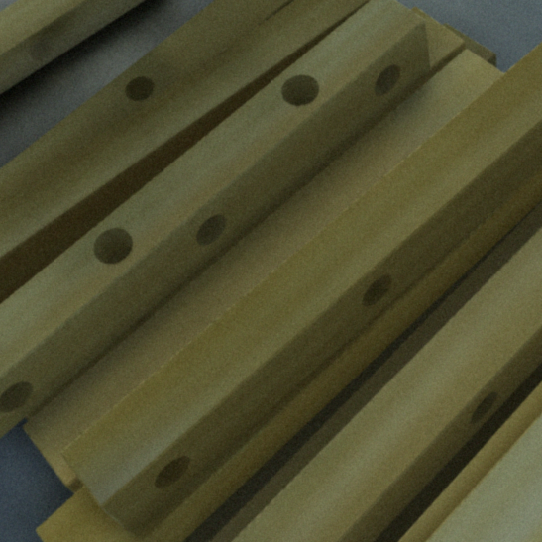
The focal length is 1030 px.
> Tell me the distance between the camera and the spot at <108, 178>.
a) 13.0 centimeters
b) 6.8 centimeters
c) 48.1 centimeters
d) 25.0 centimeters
d
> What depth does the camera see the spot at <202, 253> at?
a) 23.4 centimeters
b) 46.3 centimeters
a
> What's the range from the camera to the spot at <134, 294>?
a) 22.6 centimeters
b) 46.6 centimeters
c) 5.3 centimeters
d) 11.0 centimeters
a
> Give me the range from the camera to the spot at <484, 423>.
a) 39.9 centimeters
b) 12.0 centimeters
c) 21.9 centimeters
c
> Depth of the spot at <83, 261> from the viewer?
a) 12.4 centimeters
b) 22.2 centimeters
b
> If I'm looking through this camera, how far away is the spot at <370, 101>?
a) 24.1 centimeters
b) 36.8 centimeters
a
